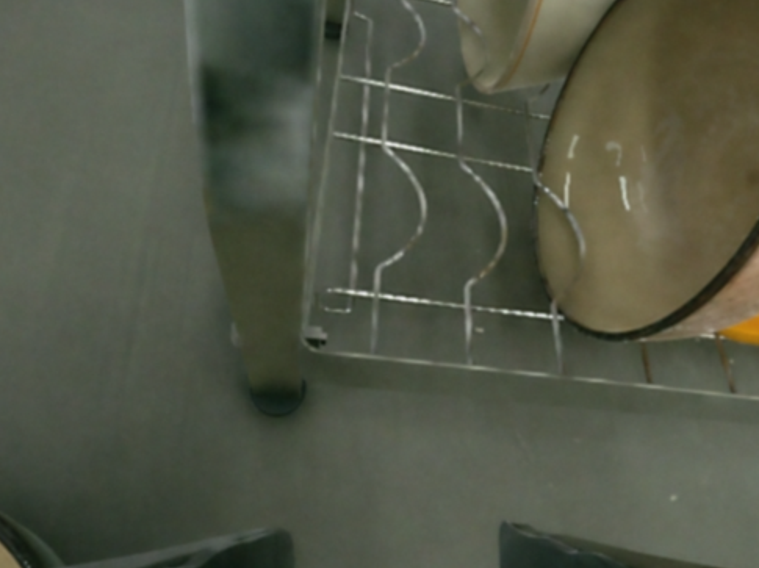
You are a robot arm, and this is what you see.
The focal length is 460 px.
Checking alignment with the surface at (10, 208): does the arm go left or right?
Left
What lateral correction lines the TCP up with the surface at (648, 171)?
4.8 inches to the right
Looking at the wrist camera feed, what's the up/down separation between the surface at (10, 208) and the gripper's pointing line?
1.1 inches up
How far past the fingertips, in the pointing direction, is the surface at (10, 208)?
About 6.2 inches
